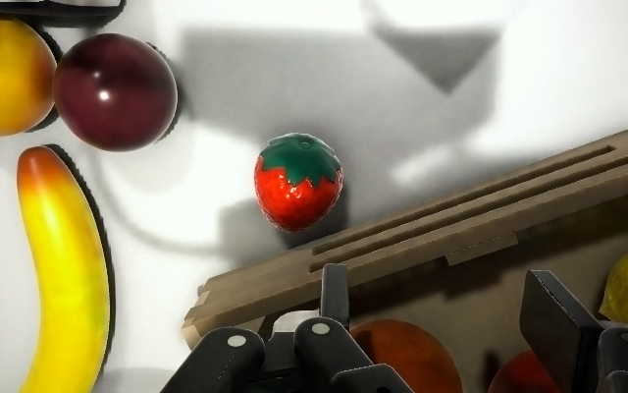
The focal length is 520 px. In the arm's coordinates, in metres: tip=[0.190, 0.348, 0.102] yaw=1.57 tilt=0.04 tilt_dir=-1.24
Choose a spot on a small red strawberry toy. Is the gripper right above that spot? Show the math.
Small red strawberry toy: pixel (292, 182)
Where the gripper would land: (401, 192)
Offset right in the image ≈ -0.053 m
Offset up in the image ≈ 0.016 m
Image right, in the arm's axes = (cos(yaw), sin(yaw)) = (cos(1.57), sin(1.57)) = (0.001, 1.000)
Image up, in the arm's axes = (-sin(yaw), cos(yaw)) = (-1.000, 0.001)
Move = offset right × image right + offset up × image up = -0.053 × (0.001, 1.000) + 0.016 × (-1.000, 0.001) = (-0.016, -0.053) m
Target = tip + move = (0.190, 0.348) + (-0.016, -0.053) = (0.174, 0.295) m
Length of the move = √((-0.016)² + (-0.053)²) = 0.055 m
Lined up (within 0.02 m)? 0.055 ≥ 0.02, so no
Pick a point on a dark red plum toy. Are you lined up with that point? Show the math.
Dark red plum toy: pixel (90, 84)
Where the gripper would land: (401, 192)
Offset right in the image ≈ -0.138 m
Offset up in the image ≈ 0.057 m
Image right, in the arm's axes = (cos(yaw), sin(yaw)) = (cos(1.57), sin(1.57)) = (0.001, 1.000)
Image up, in the arm's axes = (-sin(yaw), cos(yaw)) = (-1.000, 0.001)
Move = offset right × image right + offset up × image up = -0.138 × (0.001, 1.000) + 0.057 × (-1.000, 0.001) = (-0.057, -0.138) m
Target = tip + move = (0.190, 0.348) + (-0.057, -0.138) = (0.133, 0.210) m
Length of the move = √((-0.057)² + (-0.138)²) = 0.149 m
Lined up (within 0.02 m)? 0.149 ≥ 0.02, so no
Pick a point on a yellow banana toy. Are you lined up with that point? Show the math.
Yellow banana toy: pixel (80, 257)
Where the gripper would land: (401, 192)
Offset right in the image ≈ -0.164 m
Offset up in the image ≈ -0.033 m
Image right, in the arm's axes = (cos(yaw), sin(yaw)) = (cos(1.57), sin(1.57)) = (0.001, 1.000)
Image up, in the arm's axes = (-sin(yaw), cos(yaw)) = (-1.000, 0.001)
Move = offset right × image right + offset up × image up = -0.164 × (0.001, 1.000) + (-0.033) × (-1.000, 0.001) = (0.033, -0.164) m
Target = tip + move = (0.190, 0.348) + (0.033, -0.164) = (0.223, 0.184) m
Length of the move = √(0.033² + (-0.164)²) = 0.167 m
Lined up (within 0.02 m)? 0.167 ≥ 0.02, so no
